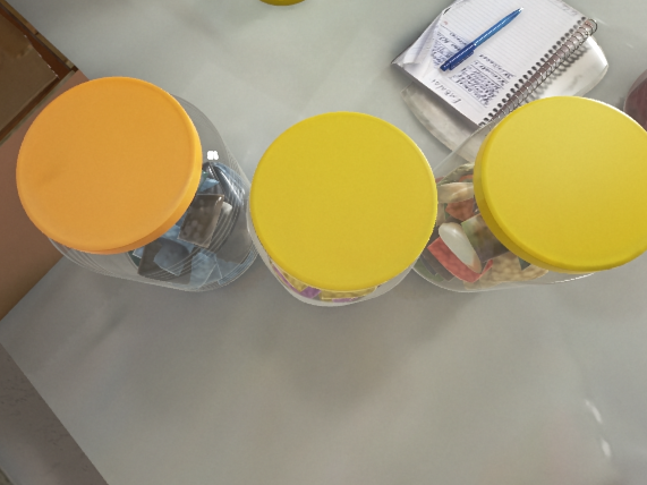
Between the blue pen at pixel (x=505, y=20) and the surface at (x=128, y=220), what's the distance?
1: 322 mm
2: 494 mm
2
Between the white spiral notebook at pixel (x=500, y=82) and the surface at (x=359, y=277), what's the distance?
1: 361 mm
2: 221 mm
1
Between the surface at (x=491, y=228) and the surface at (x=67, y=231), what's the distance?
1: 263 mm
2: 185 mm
1
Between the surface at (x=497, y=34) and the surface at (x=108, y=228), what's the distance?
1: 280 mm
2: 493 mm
2
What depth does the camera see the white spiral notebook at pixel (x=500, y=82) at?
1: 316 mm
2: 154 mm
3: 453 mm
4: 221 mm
3
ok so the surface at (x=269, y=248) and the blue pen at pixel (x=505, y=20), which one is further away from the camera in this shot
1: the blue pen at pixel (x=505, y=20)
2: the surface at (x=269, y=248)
1
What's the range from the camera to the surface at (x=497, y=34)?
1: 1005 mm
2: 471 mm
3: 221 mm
2
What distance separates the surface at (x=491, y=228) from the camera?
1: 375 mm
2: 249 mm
2
